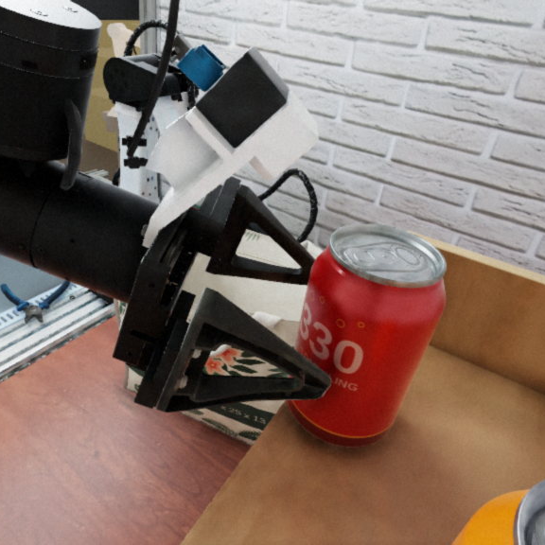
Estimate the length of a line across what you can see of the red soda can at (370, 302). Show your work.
True span: about 12.1 cm
Edges: (312, 435), (403, 230)
Apparent span = sqrt((403 - 312)^2 + (435 - 230)^2) = 224 px
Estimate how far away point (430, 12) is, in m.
0.674
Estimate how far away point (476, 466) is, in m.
0.246
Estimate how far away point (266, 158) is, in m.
0.184
